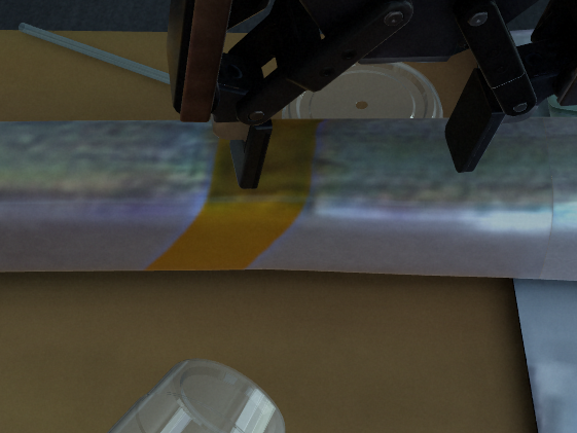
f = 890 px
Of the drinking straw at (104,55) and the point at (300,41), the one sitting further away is the drinking straw at (104,55).
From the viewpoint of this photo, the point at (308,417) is 16 in away.
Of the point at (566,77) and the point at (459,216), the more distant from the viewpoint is the point at (459,216).
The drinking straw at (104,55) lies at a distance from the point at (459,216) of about 11 in.
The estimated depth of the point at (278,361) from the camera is 17 in.
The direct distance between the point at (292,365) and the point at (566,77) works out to 8 in.
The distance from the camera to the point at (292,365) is 17 in.
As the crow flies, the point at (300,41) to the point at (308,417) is 8 in.
